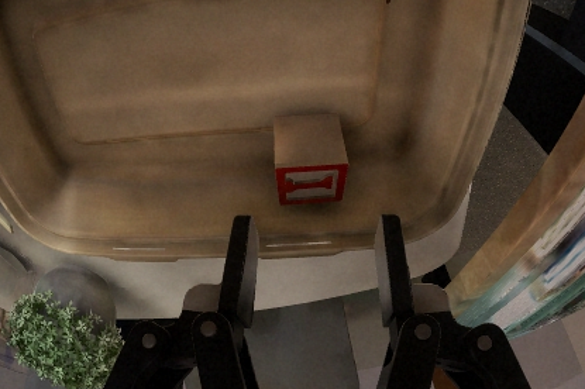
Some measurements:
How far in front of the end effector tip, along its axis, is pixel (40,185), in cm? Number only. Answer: 1.4
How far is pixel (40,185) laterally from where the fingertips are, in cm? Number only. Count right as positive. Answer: -15.9
